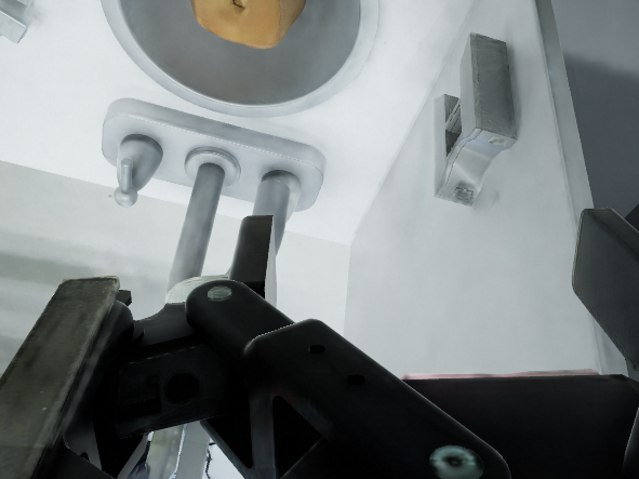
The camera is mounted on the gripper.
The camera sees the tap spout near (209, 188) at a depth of 472 mm.
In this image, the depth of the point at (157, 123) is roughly 469 mm.
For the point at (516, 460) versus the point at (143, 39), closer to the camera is the point at (516, 460).
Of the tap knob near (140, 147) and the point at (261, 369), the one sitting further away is the tap knob near (140, 147).
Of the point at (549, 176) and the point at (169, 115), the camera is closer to the point at (549, 176).
